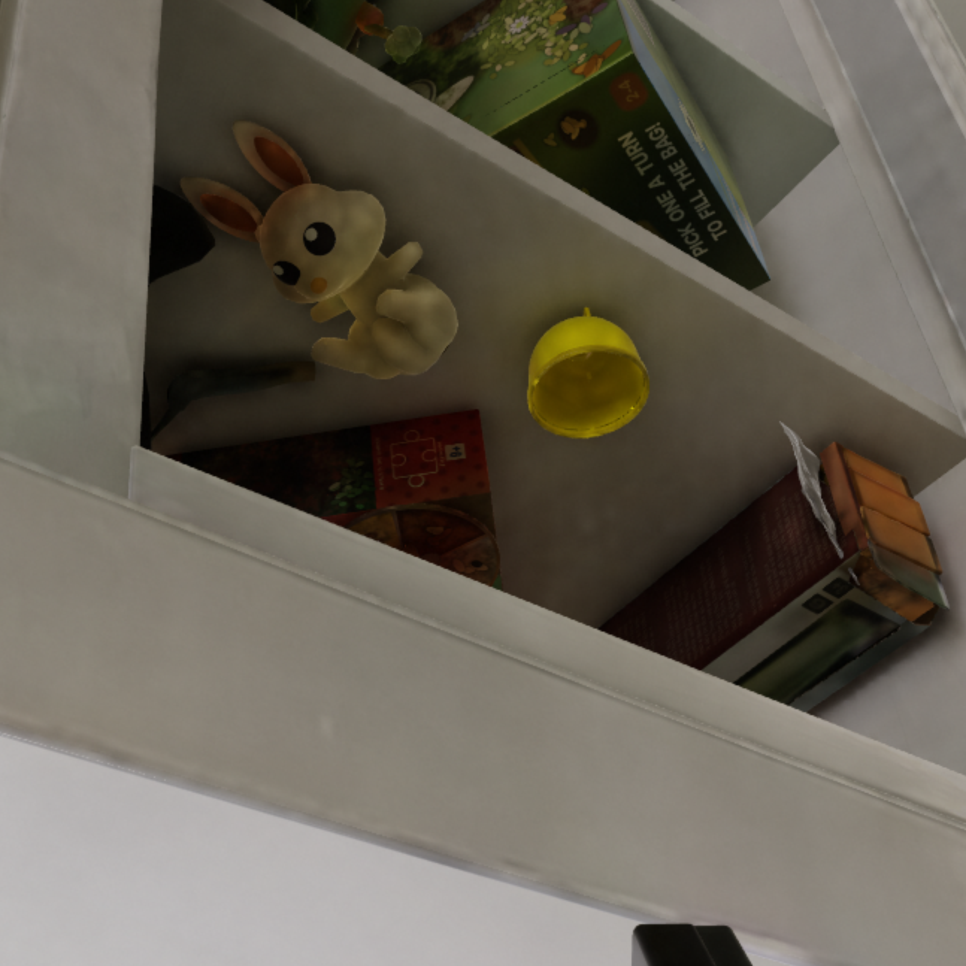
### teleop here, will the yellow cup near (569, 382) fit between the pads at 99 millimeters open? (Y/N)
Y.

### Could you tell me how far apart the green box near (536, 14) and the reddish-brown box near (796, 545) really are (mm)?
340 millimeters

